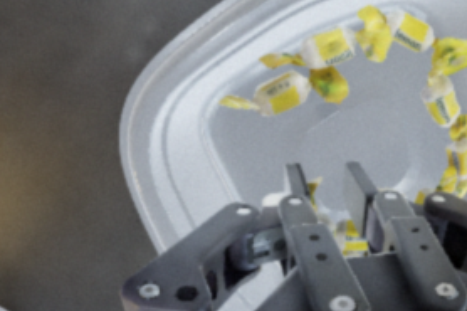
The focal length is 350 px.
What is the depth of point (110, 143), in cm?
16.6
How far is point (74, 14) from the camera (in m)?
0.150
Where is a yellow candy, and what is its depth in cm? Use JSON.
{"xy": [331, 81], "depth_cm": 14.5}
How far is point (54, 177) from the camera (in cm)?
17.2
